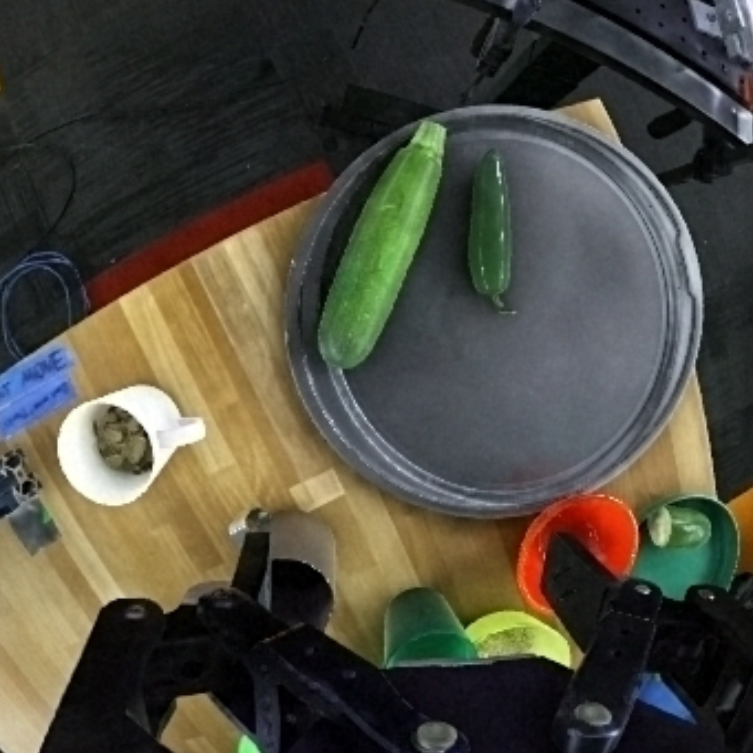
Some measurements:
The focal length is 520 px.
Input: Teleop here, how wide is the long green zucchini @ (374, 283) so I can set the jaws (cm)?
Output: About 4.3 cm.
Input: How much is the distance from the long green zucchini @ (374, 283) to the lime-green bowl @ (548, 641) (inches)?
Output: About 14.2 in.
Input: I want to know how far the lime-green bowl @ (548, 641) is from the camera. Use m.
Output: About 0.444 m.
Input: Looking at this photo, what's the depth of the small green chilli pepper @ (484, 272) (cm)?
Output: About 34.6 cm.
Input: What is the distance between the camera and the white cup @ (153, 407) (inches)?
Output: About 14.0 in.
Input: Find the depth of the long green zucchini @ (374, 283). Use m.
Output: About 0.334 m.
